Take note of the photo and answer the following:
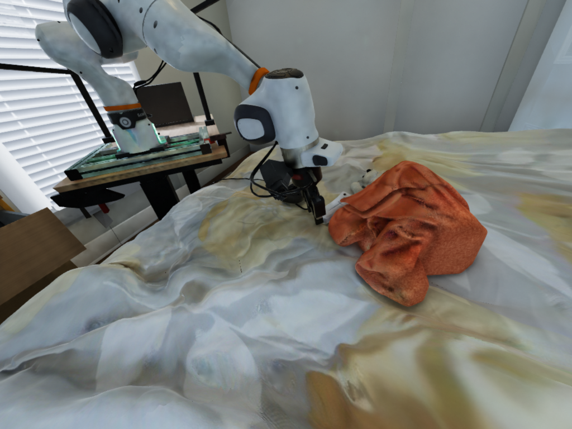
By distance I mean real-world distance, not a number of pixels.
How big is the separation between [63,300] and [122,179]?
566 millimetres

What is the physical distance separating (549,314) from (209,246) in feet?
2.124

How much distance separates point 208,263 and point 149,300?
0.123 metres

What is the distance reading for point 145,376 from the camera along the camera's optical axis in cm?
30.6

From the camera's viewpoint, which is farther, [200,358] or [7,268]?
[7,268]

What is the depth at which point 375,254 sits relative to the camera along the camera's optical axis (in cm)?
40.9

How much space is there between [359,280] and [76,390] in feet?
1.501

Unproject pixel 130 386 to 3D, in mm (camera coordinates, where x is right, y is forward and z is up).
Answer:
(-194, 264, -215)

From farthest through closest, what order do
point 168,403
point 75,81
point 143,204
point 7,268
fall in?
point 143,204 → point 75,81 → point 7,268 → point 168,403

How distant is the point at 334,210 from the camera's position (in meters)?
0.609

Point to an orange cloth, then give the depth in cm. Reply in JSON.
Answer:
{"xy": [431, 218], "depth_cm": 37.6}

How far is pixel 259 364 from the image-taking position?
0.305 metres

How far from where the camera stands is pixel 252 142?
1.510 ft

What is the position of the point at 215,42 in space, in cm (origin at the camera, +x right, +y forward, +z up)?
(-14.7, 44.4, 36.0)

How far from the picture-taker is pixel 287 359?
12.14 inches

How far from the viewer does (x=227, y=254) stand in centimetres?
50.8

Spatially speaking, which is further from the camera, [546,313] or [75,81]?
[75,81]

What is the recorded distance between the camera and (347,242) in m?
0.479
